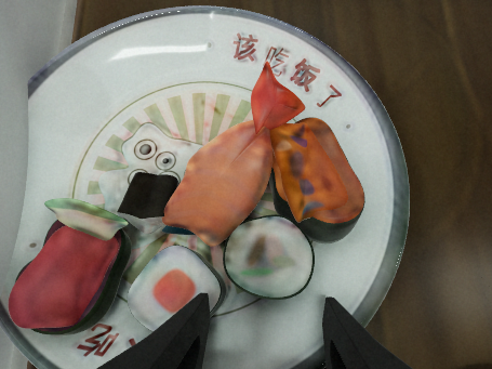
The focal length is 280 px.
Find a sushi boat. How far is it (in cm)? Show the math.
Position in the image: (317, 188)
Edges: (282, 125), (339, 240)
Size in pixels = sqrt((339 - 282)**2 + (240 - 125)**2) = 128 px
Physical size ~ 5.2 cm
Distance from the camera = focal length * physical size / size in pixels = 280 * 5.2 / 128 = 11.4 cm
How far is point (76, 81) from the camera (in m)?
0.142
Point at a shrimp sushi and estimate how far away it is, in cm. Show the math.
Position in the image: (229, 180)
Edges: (181, 234), (293, 93)
Size in pixels = sqrt((293 - 181)**2 + (234 - 93)**2) = 180 px
Physical size ~ 7.4 cm
Distance from the camera = focal length * physical size / size in pixels = 280 * 7.4 / 180 = 11.5 cm
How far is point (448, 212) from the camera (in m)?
0.148
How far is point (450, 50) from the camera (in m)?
0.173
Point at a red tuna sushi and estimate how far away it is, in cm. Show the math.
Position in the image: (78, 254)
Edges: (47, 334), (97, 205)
Size in pixels = sqrt((97 - 47)**2 + (334 - 205)**2) = 138 px
Physical size ~ 5.2 cm
Distance from the camera = focal length * physical size / size in pixels = 280 * 5.2 / 138 = 10.6 cm
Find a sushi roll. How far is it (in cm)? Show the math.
Position in the image: (265, 247)
Edges: (222, 257), (314, 257)
Size in pixels = 314 - 222 = 92 px
Physical size ~ 3.9 cm
Distance from the camera = focal length * physical size / size in pixels = 280 * 3.9 / 92 = 11.9 cm
